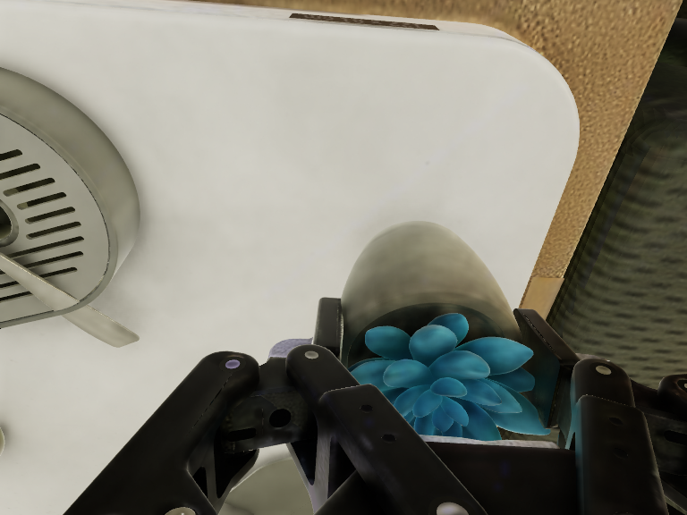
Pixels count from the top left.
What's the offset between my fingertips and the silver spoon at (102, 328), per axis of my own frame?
Looks like 14.2cm left, 3.0cm down and 5.4cm forward.
